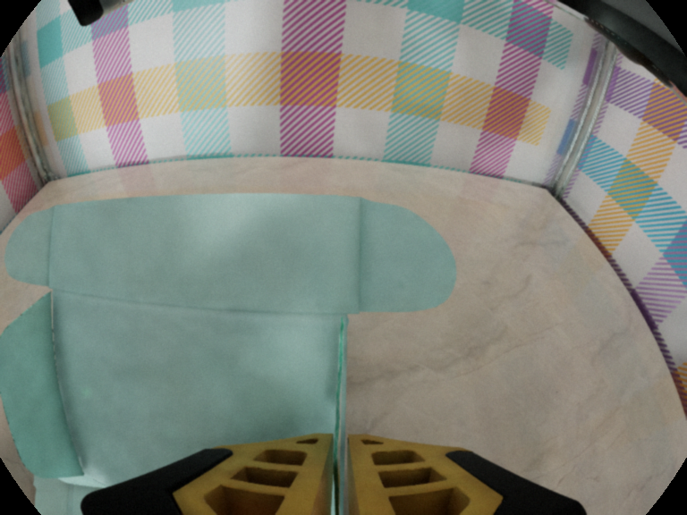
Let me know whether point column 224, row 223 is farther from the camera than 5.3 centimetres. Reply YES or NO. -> YES
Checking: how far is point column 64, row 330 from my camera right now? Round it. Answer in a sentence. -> Point column 64, row 330 sits 7 centimetres from the camera.
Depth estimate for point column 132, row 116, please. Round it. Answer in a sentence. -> Point column 132, row 116 sits 34 centimetres from the camera.
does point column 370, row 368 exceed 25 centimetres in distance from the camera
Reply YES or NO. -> NO
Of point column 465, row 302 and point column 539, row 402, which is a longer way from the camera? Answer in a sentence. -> For point column 465, row 302 versus point column 539, row 402, the deeper object is point column 465, row 302.
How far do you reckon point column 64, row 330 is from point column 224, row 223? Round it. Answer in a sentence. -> Point column 64, row 330 and point column 224, row 223 are 10 centimetres apart.
